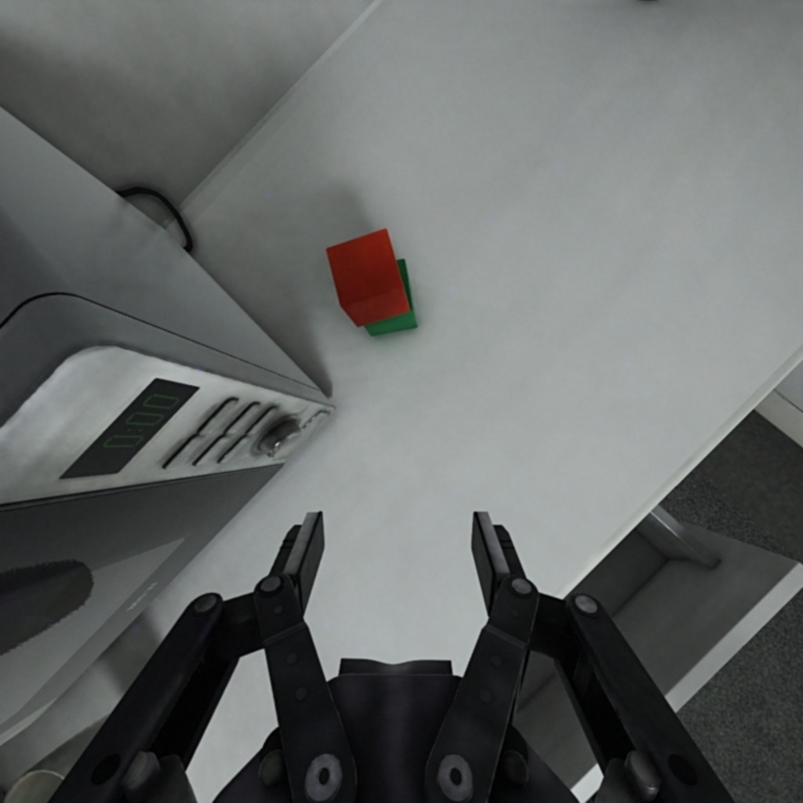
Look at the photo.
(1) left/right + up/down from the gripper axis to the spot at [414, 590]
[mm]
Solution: 14 mm right; 165 mm down
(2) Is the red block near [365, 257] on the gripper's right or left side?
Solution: left
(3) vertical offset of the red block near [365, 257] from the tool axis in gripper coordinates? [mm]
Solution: 126 mm up
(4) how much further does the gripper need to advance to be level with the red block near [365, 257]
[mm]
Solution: approx. 140 mm
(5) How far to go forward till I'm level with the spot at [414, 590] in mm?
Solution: approx. 104 mm
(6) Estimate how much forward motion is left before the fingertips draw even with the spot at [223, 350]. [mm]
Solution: approx. 49 mm
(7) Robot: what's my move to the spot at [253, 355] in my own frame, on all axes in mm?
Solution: 99 mm left; 61 mm up; 92 mm forward
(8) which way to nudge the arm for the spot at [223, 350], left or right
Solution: left
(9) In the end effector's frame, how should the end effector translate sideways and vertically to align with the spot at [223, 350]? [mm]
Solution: 97 mm left; 73 mm up
